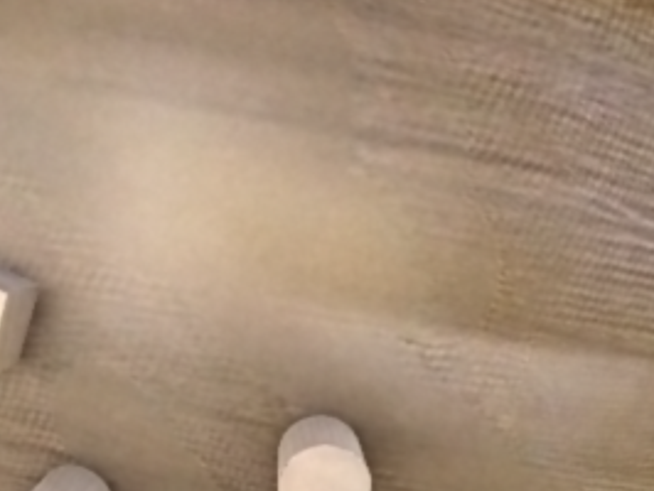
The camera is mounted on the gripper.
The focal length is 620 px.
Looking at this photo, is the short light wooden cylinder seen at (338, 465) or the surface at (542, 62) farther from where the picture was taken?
It would be the surface at (542, 62).

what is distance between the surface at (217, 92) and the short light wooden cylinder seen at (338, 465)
I get 5.0 inches.

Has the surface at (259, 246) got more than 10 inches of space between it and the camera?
no

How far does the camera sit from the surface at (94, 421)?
About 8.0 inches from the camera.

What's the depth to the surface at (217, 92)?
The camera is 8.0 inches from the surface at (217, 92).

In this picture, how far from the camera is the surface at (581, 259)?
Depth: 8.4 inches.

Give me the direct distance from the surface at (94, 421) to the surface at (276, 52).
Roughly 5.7 inches.

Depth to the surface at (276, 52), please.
8.0 inches or so.

